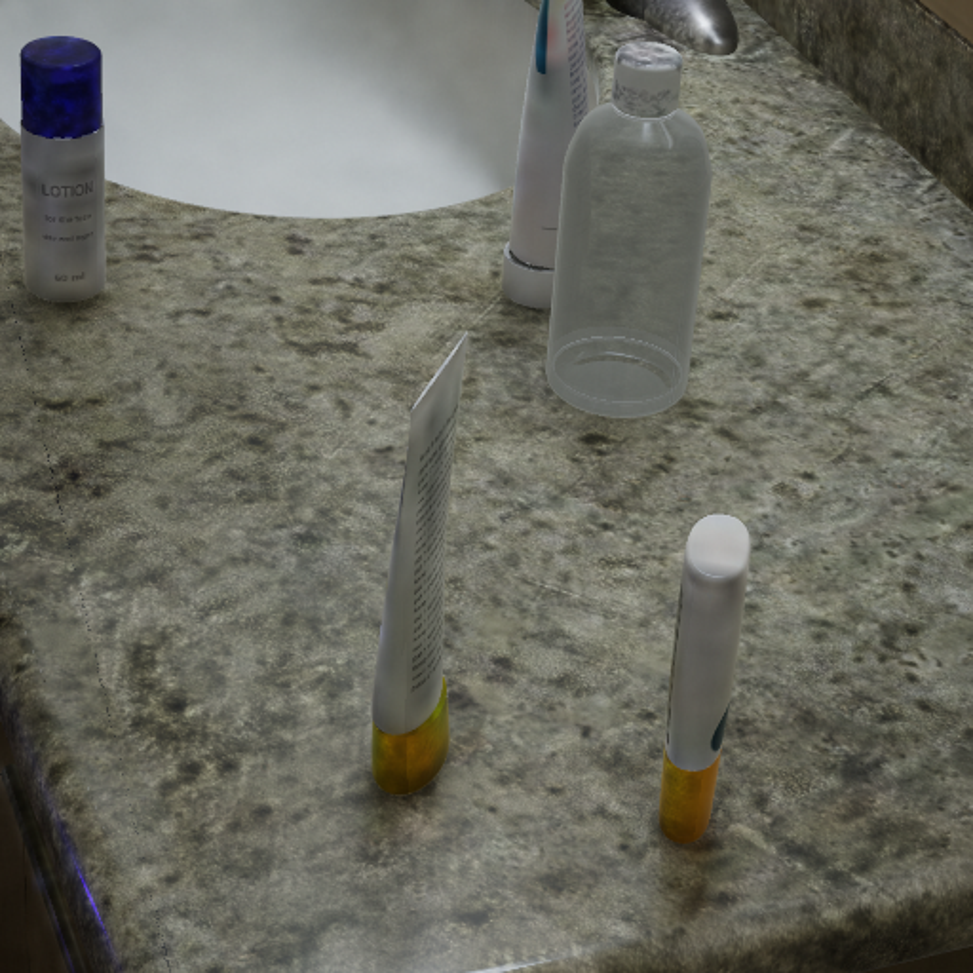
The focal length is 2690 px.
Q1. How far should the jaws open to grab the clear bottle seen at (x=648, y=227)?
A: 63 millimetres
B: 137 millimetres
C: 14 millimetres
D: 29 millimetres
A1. A

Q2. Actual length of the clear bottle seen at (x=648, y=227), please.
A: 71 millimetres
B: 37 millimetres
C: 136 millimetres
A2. C

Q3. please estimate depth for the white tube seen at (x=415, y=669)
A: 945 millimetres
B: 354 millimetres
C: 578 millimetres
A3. A

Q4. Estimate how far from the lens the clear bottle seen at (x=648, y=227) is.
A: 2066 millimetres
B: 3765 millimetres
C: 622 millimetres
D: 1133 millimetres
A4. D

